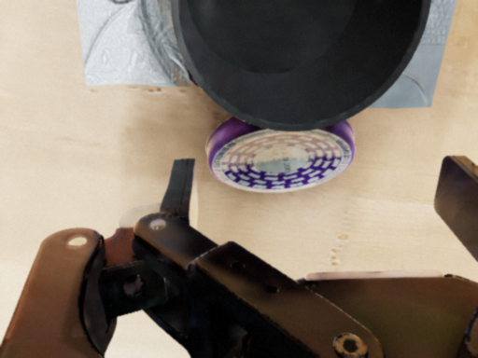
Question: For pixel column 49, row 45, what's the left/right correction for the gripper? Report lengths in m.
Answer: left: 0.107 m

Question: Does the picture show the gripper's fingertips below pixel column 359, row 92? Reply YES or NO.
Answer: YES

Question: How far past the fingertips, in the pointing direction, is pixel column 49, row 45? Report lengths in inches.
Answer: 2.3 in

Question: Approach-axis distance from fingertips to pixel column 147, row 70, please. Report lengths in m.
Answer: 0.058 m

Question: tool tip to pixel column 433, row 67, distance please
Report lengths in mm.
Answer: 93 mm

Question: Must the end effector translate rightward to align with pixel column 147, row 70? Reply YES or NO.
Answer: NO

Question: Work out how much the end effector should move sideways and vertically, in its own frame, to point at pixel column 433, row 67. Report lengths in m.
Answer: right: 0.068 m; up: 0.019 m

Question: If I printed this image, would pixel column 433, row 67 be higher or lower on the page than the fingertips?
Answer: higher

